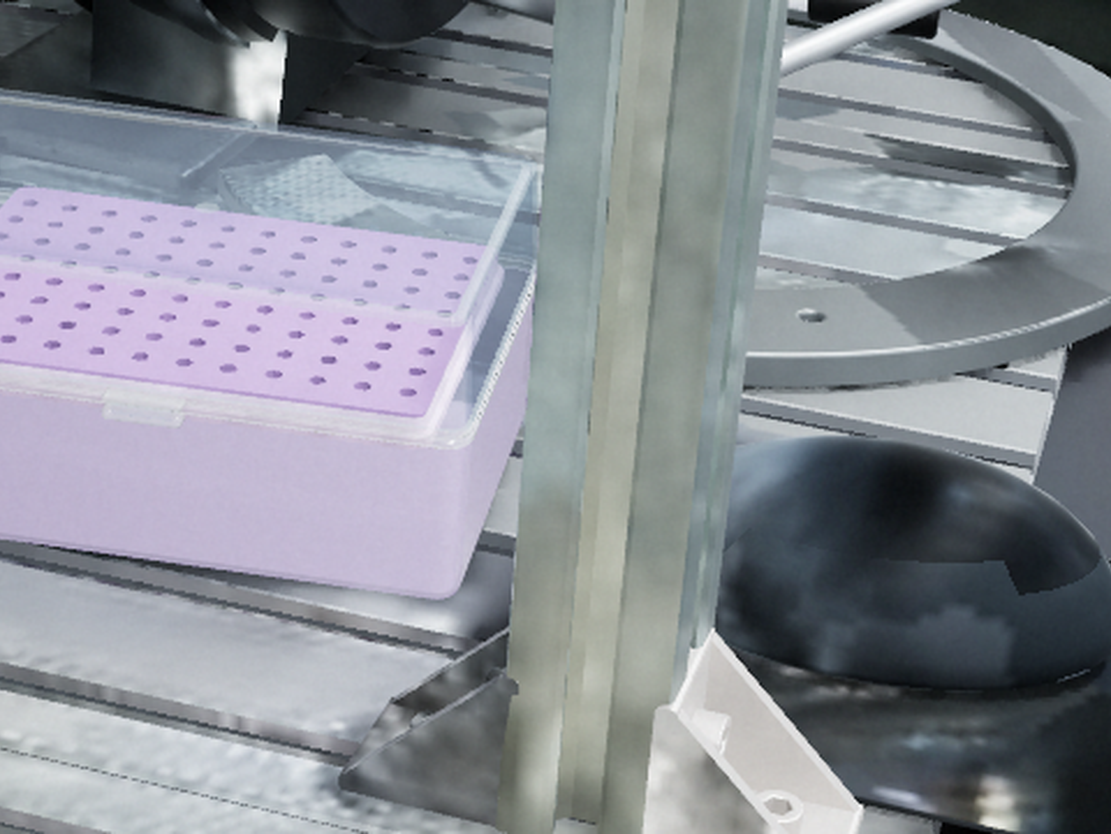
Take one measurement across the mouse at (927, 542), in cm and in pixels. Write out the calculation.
Actual span ≈ 4.9 cm
Edge pixels: (910, 689), (939, 447)
Span in pixels = √((939 - 910)² + (689 - 447)²) = 244 px
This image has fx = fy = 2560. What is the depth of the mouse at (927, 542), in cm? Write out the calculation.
Depth = focal length × actual span / span in pixels = 2560 × 4.9 / 244 = 51.4 cm
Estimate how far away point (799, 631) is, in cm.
49.4
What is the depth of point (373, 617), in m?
0.51
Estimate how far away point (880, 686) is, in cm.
49.9
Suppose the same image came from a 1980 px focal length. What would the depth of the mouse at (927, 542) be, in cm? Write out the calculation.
Depth = focal length × actual span / span in pixels = 1980 × 4.9 / 244 = 39.8 cm
